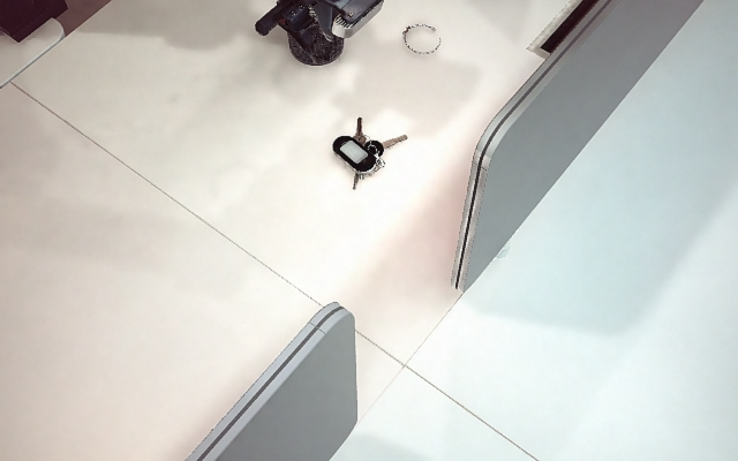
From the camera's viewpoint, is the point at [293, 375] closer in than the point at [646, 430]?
yep
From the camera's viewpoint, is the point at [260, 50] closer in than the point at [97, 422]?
nope
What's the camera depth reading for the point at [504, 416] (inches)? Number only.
41.9
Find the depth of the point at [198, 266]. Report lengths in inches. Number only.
45.8
